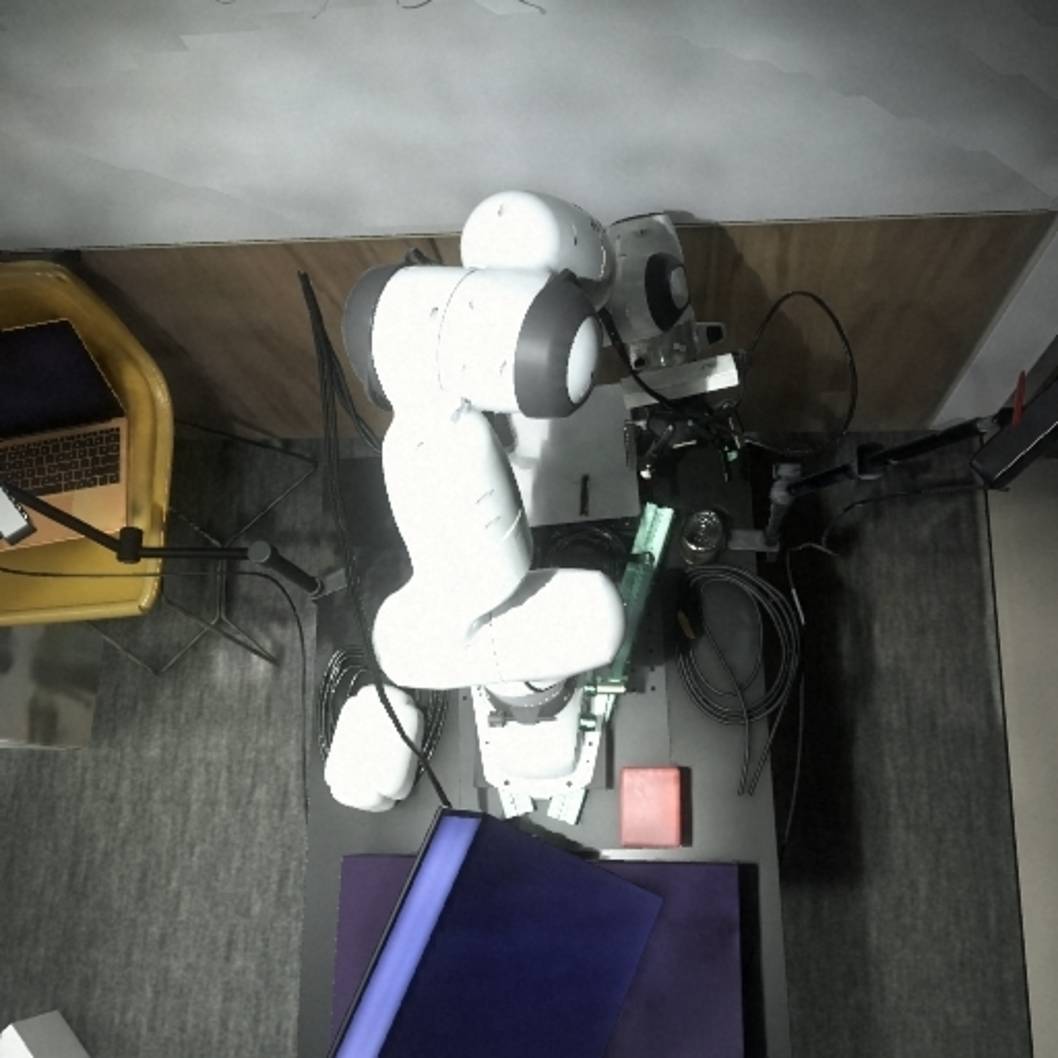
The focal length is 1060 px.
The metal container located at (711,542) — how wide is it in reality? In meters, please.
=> 0.06 metres
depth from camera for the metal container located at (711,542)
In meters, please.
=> 1.39 metres
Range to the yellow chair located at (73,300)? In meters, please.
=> 1.61 metres
